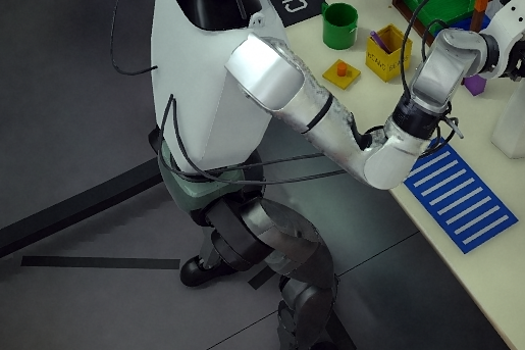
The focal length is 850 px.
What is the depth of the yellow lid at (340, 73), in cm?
142.7
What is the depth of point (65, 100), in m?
2.377
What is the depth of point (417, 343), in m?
2.001
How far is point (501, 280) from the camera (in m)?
1.225
